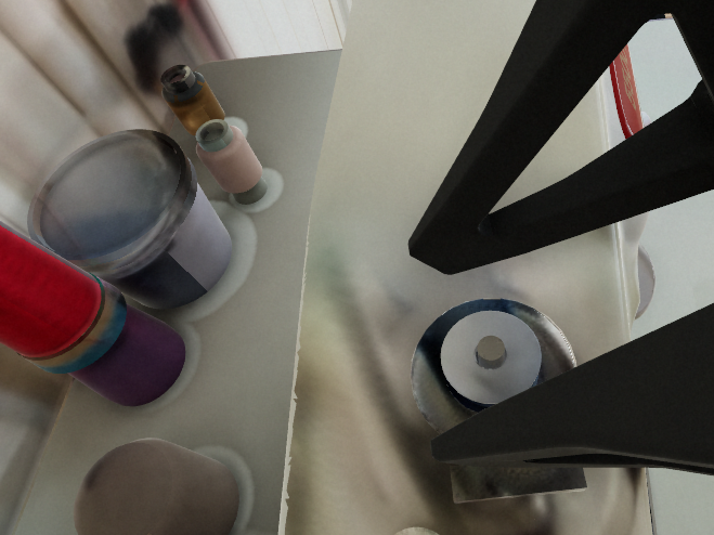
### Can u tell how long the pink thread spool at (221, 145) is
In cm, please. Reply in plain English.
My estimate is 7.5cm.

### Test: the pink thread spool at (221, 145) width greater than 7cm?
no

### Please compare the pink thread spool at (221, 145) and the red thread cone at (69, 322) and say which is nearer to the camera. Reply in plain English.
The red thread cone is nearer the lens.

